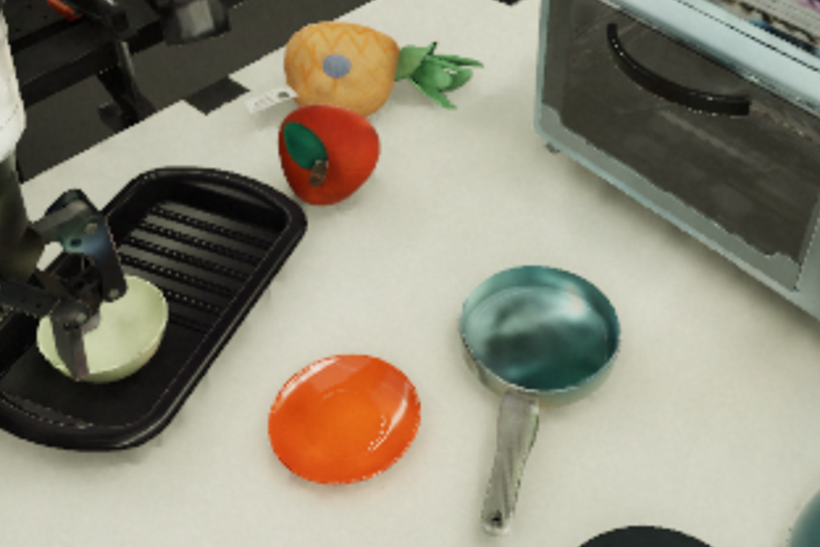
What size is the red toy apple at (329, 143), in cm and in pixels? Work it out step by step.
True span ≈ 7.8 cm
Edge pixels: (329, 105), (329, 205)
Apparent span = 205 - 105 = 100 px
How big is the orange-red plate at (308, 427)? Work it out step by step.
True span ≈ 9.8 cm
Edge pixels: (268, 419), (419, 419)
Apparent span = 419 - 268 = 151 px
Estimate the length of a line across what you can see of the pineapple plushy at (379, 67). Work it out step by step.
True span ≈ 18.0 cm
Edge pixels: (284, 69), (483, 65)
Apparent span = √((483 - 284)² + (69 - 65)²) = 199 px
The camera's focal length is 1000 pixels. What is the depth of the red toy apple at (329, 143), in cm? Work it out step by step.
Depth = focal length · true span / apparent span = 1000 · 7.8 / 100 = 78.0 cm
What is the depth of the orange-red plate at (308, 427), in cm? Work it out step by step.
Depth = focal length · true span / apparent span = 1000 · 9.8 / 151 = 64.9 cm
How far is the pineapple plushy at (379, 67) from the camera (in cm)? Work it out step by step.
Depth = focal length · true span / apparent span = 1000 · 18.0 / 199 = 90.5 cm
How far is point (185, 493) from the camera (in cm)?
61.9
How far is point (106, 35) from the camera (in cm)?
89.1
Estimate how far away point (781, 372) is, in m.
0.70
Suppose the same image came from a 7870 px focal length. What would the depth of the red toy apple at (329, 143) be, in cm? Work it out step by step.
Depth = focal length · true span / apparent span = 7870 · 7.8 / 100 = 613.9 cm
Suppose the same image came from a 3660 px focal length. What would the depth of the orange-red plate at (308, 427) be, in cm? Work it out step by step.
Depth = focal length · true span / apparent span = 3660 · 9.8 / 151 = 237.5 cm
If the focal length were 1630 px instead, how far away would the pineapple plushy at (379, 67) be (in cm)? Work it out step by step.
Depth = focal length · true span / apparent span = 1630 · 18.0 / 199 = 147.4 cm
